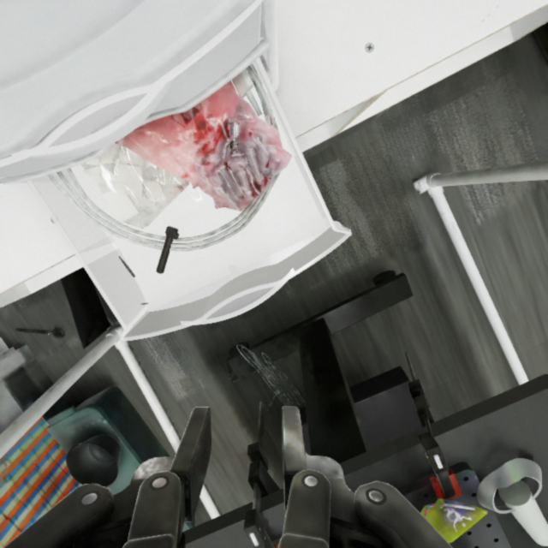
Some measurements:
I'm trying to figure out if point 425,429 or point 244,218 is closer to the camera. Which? point 244,218
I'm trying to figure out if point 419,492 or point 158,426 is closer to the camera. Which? point 419,492
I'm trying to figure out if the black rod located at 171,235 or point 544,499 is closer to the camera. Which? the black rod located at 171,235
